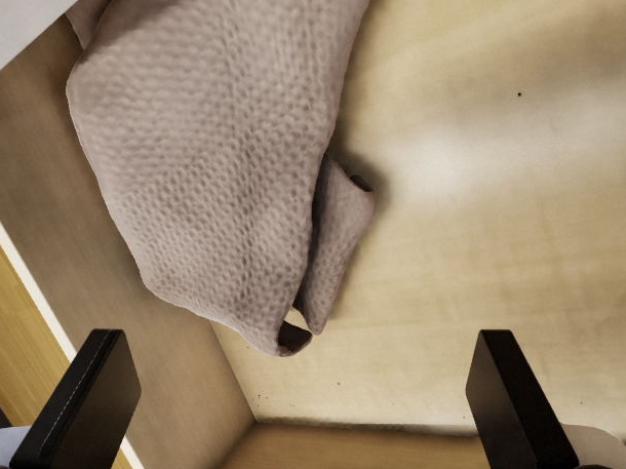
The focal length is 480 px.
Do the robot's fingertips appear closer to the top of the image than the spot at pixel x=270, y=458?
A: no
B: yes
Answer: B
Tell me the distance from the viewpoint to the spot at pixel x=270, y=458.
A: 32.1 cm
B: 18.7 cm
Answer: A
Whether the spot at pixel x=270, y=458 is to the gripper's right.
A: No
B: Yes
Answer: A
